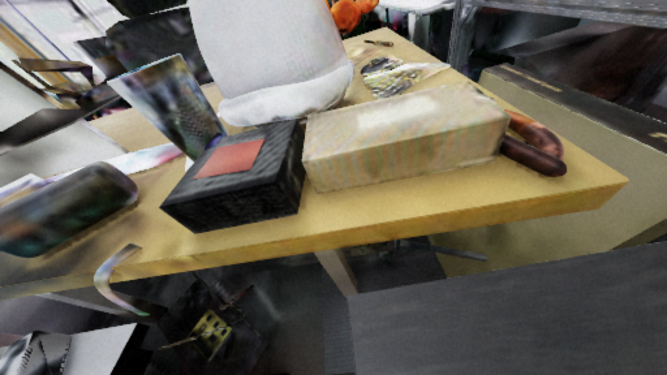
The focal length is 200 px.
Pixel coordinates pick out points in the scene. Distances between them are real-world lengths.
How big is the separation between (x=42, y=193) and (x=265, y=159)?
27.2 centimetres

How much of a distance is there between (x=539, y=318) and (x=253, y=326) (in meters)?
1.021

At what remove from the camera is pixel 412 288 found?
0.143 metres

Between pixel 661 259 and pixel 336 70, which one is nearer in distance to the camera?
pixel 661 259

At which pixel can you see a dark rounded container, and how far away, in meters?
(67, 199), 0.229 meters

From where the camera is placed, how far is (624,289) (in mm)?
115

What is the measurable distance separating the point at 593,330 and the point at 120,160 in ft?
2.098

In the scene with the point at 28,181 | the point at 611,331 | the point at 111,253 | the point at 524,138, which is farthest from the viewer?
the point at 28,181

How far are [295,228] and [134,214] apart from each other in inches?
9.45

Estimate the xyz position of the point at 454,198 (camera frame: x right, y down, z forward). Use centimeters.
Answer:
(9.4, 0.9, 15.6)

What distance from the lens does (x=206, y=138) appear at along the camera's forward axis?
0.901 ft

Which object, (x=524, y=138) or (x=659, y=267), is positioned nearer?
(x=659, y=267)

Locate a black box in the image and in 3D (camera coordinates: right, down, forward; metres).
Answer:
(253,180), at (-0.067, -0.006, 0.166)

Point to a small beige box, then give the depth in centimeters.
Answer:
[405,129], 16.2 centimeters

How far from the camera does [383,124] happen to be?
0.576 feet

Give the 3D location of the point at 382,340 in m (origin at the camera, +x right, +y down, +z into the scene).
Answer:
(0.031, 0.098, 0.127)

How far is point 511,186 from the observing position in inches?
5.93

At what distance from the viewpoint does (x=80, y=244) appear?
0.802 feet

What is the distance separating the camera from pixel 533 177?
0.151 metres

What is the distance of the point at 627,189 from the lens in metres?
0.270
